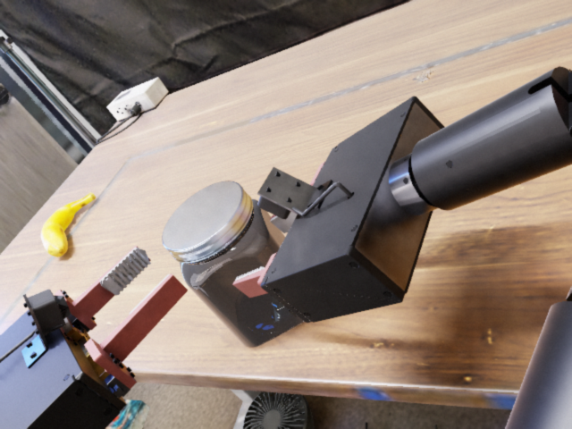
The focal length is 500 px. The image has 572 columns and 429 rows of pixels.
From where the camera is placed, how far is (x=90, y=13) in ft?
3.734

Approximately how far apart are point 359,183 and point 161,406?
165.7cm

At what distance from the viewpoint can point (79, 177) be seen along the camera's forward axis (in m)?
1.104

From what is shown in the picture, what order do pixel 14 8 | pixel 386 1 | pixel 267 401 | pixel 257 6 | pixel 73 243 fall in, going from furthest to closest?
pixel 267 401
pixel 14 8
pixel 257 6
pixel 386 1
pixel 73 243

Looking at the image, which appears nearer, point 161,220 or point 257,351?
point 257,351

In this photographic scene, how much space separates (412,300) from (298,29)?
0.756 metres

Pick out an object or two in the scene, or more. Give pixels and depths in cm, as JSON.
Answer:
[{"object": "white box", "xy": [124, 110], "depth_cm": 122.4}, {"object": "banana", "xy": [54, 229], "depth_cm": 86.0}, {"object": "silver jar lid", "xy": [220, 210], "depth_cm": 41.4}]

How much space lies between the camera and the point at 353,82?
768 millimetres

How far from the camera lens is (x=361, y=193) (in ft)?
0.970

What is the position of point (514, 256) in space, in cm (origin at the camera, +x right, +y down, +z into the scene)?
(18.2, 3.3, 40.2)

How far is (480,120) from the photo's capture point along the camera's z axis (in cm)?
24.5

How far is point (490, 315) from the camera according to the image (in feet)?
1.230

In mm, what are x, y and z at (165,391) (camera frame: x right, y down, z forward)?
(-426, 626, 1784)

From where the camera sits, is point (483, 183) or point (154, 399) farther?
point (154, 399)

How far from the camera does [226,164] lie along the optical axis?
0.784 meters

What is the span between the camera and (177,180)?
2.733ft

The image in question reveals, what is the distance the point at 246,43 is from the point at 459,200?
92.9 centimetres

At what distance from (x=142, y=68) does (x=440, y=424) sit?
1.129 meters
